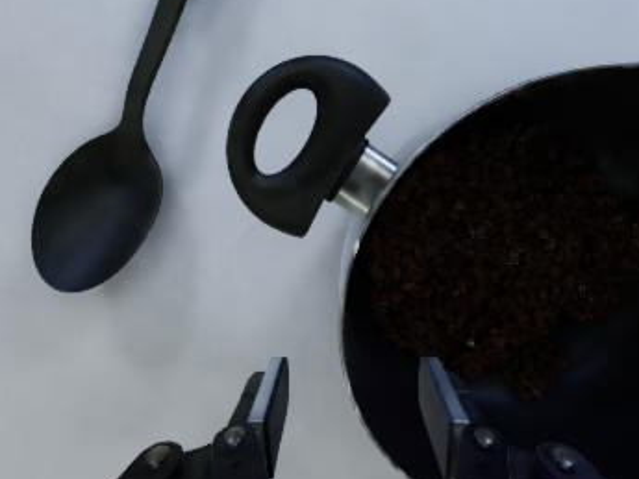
Of pixel <250, 470> and the coffee beans at <447, 348>, the lower depth value goes to pixel <250, 470>.
Pixel <493, 15> and the coffee beans at <447, 348> are 0.247 m apart.
Looking through the camera, the black spoon at <117, 208> is about 0.267 m away.
Pixel <50, 122> is at a depth of 0.260 m.
The photo places pixel <358, 267> at a depth of 0.263 m.
Pixel <493, 15> sits 0.225 m from the camera.
